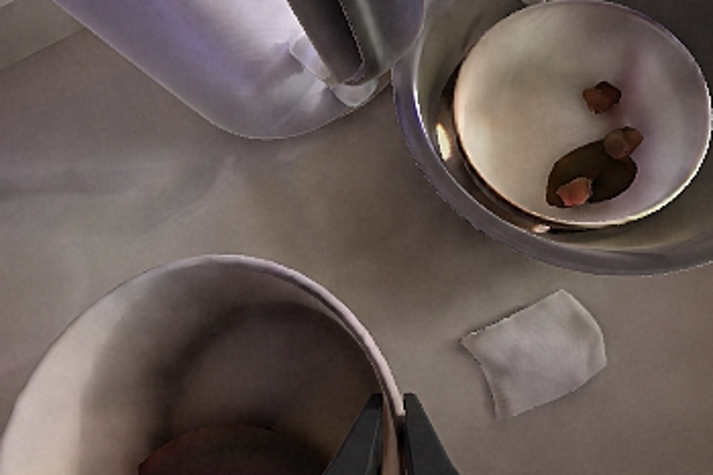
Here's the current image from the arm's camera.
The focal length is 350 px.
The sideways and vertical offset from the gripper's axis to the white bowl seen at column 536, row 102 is 9 centimetres right and 9 centimetres up.
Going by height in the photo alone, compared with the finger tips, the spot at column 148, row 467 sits lower.
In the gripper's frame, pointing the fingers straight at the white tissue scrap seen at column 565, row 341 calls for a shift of 10 centimetres right and 5 centimetres down.
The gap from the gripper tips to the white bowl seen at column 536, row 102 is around 20 centimetres.
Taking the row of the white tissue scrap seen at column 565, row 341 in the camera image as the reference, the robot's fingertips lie below it.
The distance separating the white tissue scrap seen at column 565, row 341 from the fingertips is 15 centimetres.
